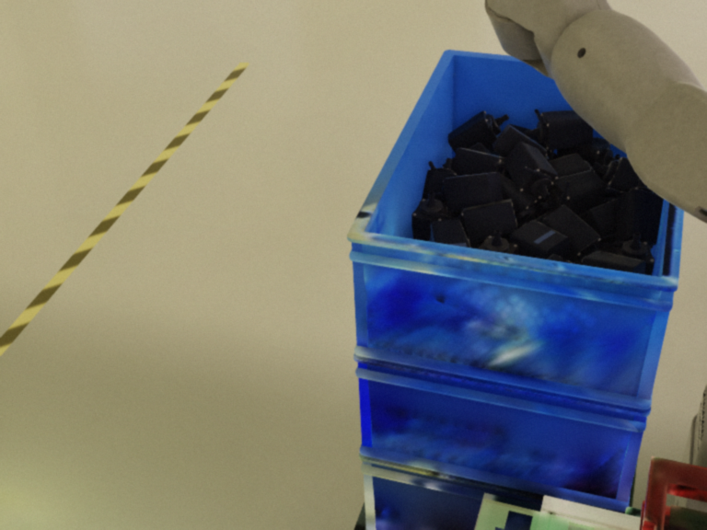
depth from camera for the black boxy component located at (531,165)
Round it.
123 centimeters

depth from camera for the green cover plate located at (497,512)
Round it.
98 centimeters

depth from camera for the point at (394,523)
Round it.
132 centimeters

